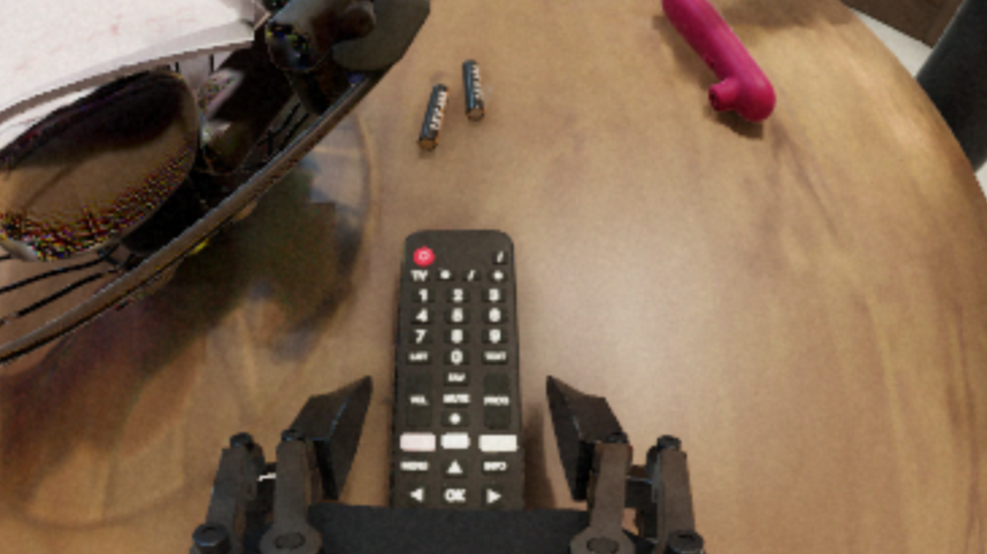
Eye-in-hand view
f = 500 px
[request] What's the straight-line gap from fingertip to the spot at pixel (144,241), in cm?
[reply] 14.8 centimeters
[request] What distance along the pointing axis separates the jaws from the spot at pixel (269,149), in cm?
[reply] 8.8 centimeters
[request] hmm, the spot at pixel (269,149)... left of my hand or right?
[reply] Left
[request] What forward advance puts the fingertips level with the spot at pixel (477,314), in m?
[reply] 0.010 meters
